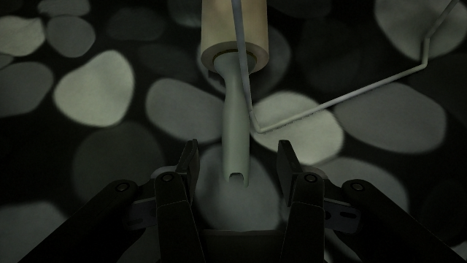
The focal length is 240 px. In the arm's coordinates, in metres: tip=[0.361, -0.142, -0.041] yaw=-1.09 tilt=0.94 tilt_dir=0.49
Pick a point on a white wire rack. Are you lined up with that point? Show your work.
White wire rack: at (240, 33)
Going straight down, the gripper lands at: (236, 169)
Gap right in the image ≈ 0.002 m
Gap up in the image ≈ 0.062 m
Image right, in the arm's axes = (cos(yaw), sin(yaw)) = (cos(-1.09), sin(-1.09)) = (0.462, -0.887)
Image up, in the arm's axes = (-sin(yaw), cos(yaw)) = (0.887, 0.462)
Move = gap right × image right + gap up × image up = 0.002 × (0.462, -0.887) + 0.062 × (0.887, 0.462) = (0.056, 0.027) m
New position = tip + move = (0.361, -0.142) + (0.056, 0.027) = (0.417, -0.115) m
Length of the move = √(0.056² + 0.027²) = 0.062 m
Lined up (within 0.02 m)? 0.062 ≥ 0.02, so no
